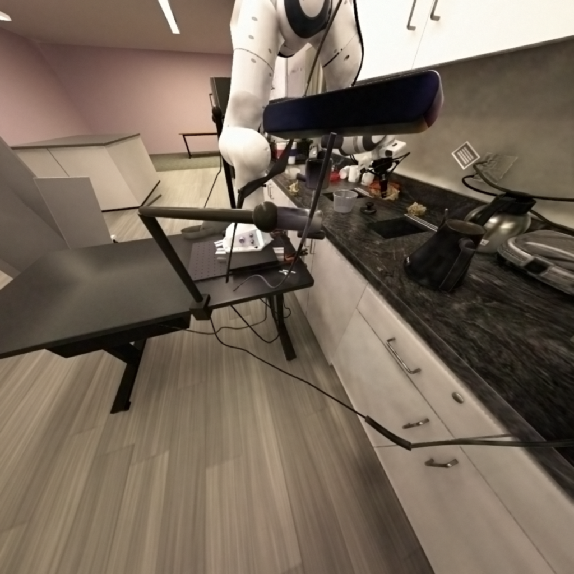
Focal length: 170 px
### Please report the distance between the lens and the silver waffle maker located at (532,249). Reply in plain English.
Its depth is about 49.5 centimeters.

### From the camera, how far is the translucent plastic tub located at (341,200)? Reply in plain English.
Approximately 82.1 centimeters.

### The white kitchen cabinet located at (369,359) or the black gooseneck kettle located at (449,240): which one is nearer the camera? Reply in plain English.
The black gooseneck kettle sits closer.

